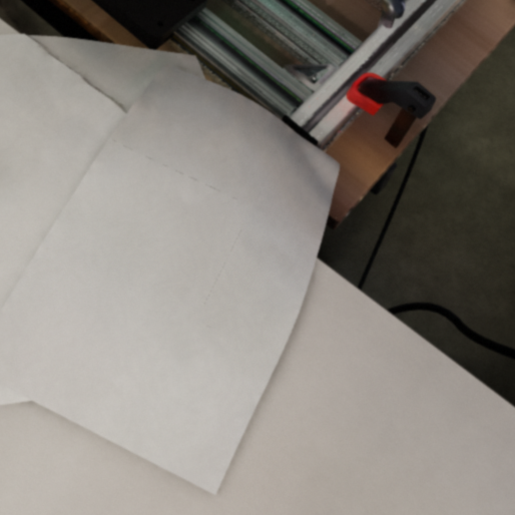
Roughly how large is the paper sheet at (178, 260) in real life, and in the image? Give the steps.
Real span: about 26.7 cm
Opposite edges: (91, 430), (259, 104)
Apparent span = sqrt((259 - 91)^2 + (430 - 104)^2) = 367 px
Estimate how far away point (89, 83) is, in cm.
57.4
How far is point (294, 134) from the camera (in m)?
0.596
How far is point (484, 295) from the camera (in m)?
1.463
